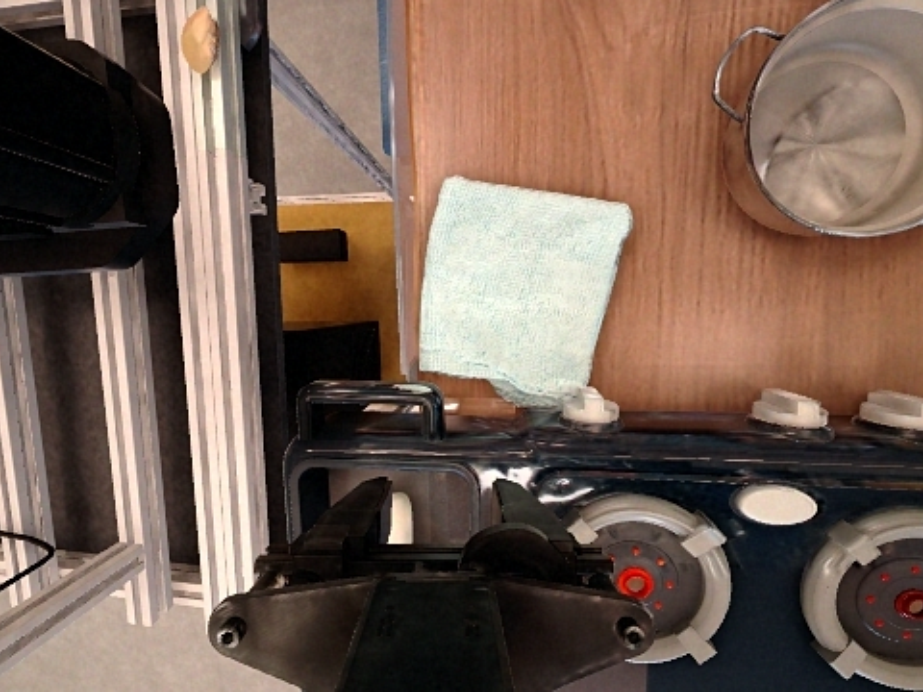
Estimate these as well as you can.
gripper aperture needed for the light teal cloth at (539,339), in mm? Digits only.
=> 102
How far does the camera sit from the silver metal pot at (858,91), in mm? Digits only.
=> 180
Find the depth of the light teal cloth at (539,339). [mm] Digits only.
=> 207
Estimate the distance that separates the light teal cloth at (539,339) and the silver metal pot at (858,91). [mm] Digits only.
=> 192
